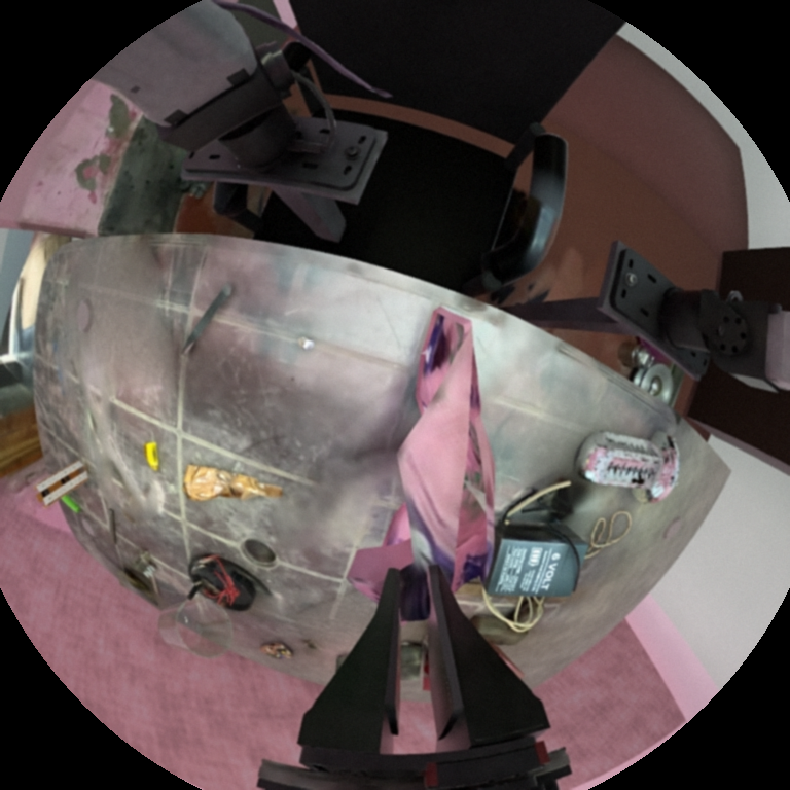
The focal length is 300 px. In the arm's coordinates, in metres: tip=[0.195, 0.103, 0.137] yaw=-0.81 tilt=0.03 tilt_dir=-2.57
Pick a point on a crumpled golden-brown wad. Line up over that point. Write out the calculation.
Crumpled golden-brown wad: at (200, 479)
Where the gripper would land: (405, 439)
Offset right in the picture ≈ -0.236 m
Offset up in the picture ≈ -0.053 m
Picture right, in the arm's axes = (cos(yaw), sin(yaw)) = (cos(-0.81), sin(-0.81)) = (0.689, -0.724)
Picture up, in the arm's axes = (-sin(yaw), cos(yaw)) = (0.724, 0.689)
Move = offset right × picture right + offset up × picture up = -0.236 × (0.689, -0.724) + (-0.053) × (0.724, 0.689) = (-0.201, 0.134) m
New position = tip + move = (0.195, 0.103) + (-0.201, 0.134) = (-0.006, 0.237) m
Length of the move = √((-0.201)² + 0.134²) = 0.242 m
Lined up before the move (within 0.02 m)? 0.242 ≥ 0.02, so no
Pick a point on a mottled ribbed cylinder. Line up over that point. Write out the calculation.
Mottled ribbed cylinder: at (648, 458)
Where the gripper would land: (405, 439)
Offset right in the picture ≈ 0.278 m
Offset up in the picture ≈ -0.021 m
Picture right, in the arm's axes = (cos(yaw), sin(yaw)) = (cos(-0.81), sin(-0.81)) = (0.689, -0.724)
Picture up, in the arm's axes = (-sin(yaw), cos(yaw)) = (0.724, 0.689)
Move = offset right × picture right + offset up × picture up = 0.278 × (0.689, -0.724) + (-0.021) × (0.724, 0.689) = (0.176, -0.216) m
New position = tip + move = (0.195, 0.103) + (0.176, -0.216) = (0.371, -0.113) m
Length of the move = √(0.176² + (-0.216)²) = 0.279 m
Lined up before the move (within 0.02 m)? 0.279 ≥ 0.02, so no
